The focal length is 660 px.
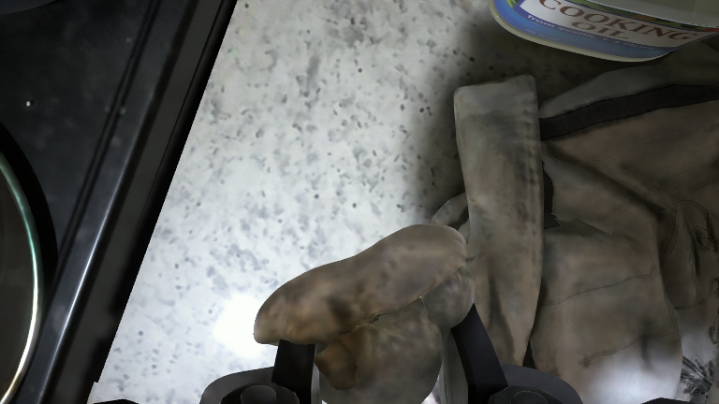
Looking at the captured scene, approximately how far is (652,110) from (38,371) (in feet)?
1.124

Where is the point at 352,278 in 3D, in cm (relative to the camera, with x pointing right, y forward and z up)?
(-0.1, 12.1, -1.4)

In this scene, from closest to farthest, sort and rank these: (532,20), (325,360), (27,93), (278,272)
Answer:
(325,360) → (532,20) → (27,93) → (278,272)

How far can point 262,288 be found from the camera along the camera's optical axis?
389 millimetres

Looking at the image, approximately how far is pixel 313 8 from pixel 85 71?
128 mm

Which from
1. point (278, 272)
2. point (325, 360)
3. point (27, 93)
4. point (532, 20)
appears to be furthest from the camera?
point (278, 272)

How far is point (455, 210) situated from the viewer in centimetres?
36.8

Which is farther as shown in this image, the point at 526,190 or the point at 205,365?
the point at 205,365

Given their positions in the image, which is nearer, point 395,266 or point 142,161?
point 395,266

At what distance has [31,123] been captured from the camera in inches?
13.58

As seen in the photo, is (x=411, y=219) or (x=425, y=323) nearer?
(x=425, y=323)

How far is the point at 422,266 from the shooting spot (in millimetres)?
121

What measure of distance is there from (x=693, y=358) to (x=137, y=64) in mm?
334

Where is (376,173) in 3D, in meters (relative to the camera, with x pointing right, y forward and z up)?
(0.010, 0.381, 0.016)

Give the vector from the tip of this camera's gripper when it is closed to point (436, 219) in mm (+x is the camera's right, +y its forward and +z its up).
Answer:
(38, 228, 20)

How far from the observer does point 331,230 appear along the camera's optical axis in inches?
15.15

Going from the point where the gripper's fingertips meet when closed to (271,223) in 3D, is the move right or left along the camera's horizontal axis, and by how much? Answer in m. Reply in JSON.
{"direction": "left", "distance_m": 0.057}

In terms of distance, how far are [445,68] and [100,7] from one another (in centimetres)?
18.7

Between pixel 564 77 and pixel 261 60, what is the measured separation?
0.567ft

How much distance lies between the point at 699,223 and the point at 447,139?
0.478ft

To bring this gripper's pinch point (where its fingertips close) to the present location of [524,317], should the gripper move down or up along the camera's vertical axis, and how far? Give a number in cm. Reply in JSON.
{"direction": "down", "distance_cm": 2.4}

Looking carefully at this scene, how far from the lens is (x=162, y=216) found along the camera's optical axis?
38.9 centimetres

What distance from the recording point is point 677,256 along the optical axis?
0.345m

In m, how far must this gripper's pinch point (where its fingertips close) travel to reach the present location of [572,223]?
0.213

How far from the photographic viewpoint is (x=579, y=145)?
0.336 m

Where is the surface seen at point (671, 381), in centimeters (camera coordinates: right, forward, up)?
(15.9, 33.6, -9.1)

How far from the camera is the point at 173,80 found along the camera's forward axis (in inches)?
13.46
